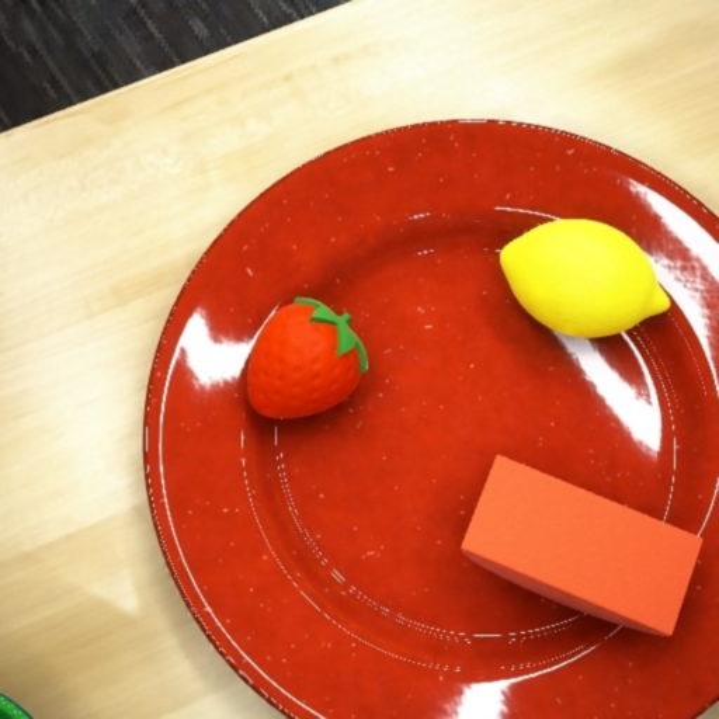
What's the as-the-crow-flies distance from the yellow lemon at pixel (590, 260) to the orange-red block at pixel (559, 561)?
4.4 inches
Need depth of the spot at pixel (531, 697) from the camera.
14.6 inches
The spot at pixel (129, 478) is how far from the camera?
16.4 inches
For this photo, is the orange-red block at pixel (559, 561) or the spot at pixel (443, 202) closer to the camera?
the orange-red block at pixel (559, 561)
